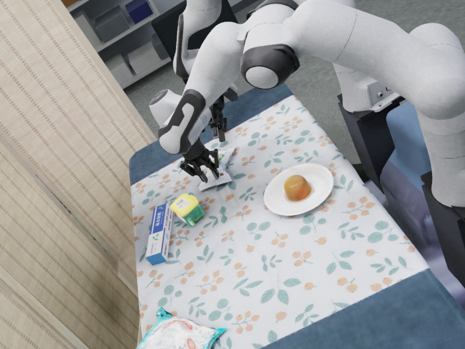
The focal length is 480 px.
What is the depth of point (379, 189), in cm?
169.0
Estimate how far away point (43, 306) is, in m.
1.648
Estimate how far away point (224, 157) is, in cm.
165.5
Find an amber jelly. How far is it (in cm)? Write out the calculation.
Location: (294, 191)
Edges: (284, 188), (313, 188)
Apparent size = 313 - 284 = 29 px
Physical size: about 8.3 cm
Distance = focal length * physical size / apparent size = 480 * 8.3 / 29 = 137.4 cm
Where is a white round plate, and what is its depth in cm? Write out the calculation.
Location: (279, 203)
Edges: (266, 205), (331, 173)
Apparent size = sqrt((331 - 266)^2 + (205 - 173)^2) = 72 px
Physical size: about 20.3 cm
Distance = focal length * physical size / apparent size = 480 * 20.3 / 72 = 135.3 cm
